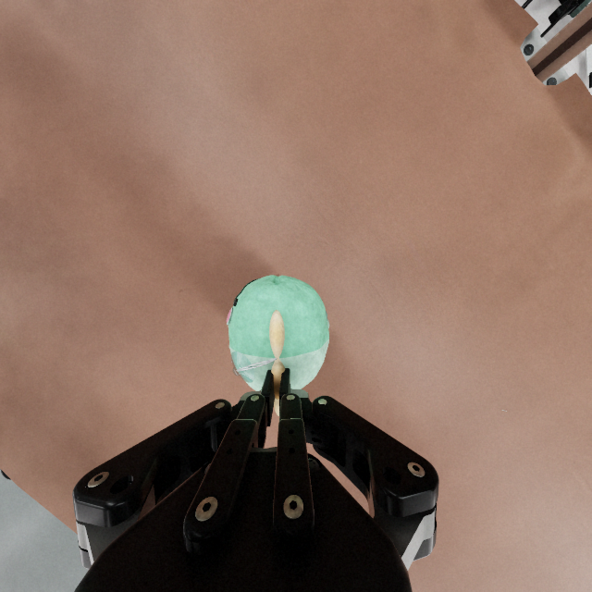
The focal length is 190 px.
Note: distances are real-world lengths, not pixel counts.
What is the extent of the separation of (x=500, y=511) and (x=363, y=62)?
0.86m

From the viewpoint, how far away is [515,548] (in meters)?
0.40

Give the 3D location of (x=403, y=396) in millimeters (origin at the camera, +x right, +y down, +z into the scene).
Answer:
(202, 189, 355)

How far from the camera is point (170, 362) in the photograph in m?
0.34

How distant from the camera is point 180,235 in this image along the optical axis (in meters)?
0.32

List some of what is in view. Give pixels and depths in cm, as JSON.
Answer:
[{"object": "green dinosaur plush", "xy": [287, 330], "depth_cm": 15.1}]

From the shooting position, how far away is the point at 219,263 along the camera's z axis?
325 millimetres

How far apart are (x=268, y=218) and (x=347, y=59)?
0.27 m

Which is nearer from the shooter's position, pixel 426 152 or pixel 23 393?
pixel 426 152

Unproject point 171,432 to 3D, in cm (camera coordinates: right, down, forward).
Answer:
(-5.7, 6.3, 8.7)

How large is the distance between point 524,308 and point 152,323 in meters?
0.67

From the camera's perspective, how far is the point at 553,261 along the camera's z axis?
329 mm

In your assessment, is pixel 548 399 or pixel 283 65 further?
pixel 548 399

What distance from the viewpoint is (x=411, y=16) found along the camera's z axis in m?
0.29

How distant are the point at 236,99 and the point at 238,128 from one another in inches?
1.63

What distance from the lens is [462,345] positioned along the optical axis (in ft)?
1.13

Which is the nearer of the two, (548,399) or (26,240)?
(26,240)

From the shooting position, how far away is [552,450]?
14.55 inches
